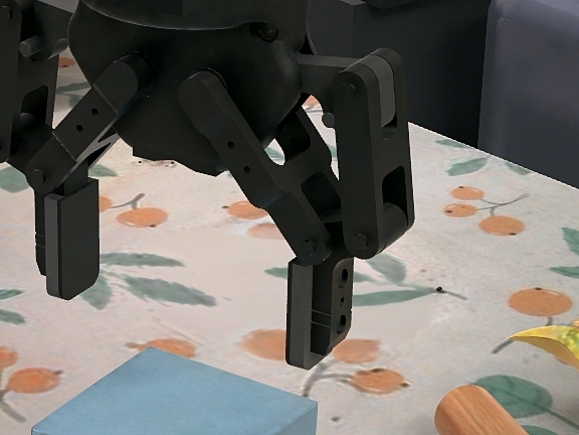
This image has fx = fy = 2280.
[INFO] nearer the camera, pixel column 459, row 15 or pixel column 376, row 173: pixel column 376, row 173
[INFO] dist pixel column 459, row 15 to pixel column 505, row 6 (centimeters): 10
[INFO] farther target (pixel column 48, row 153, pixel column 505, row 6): pixel column 505, row 6
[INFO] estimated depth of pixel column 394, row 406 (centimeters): 91
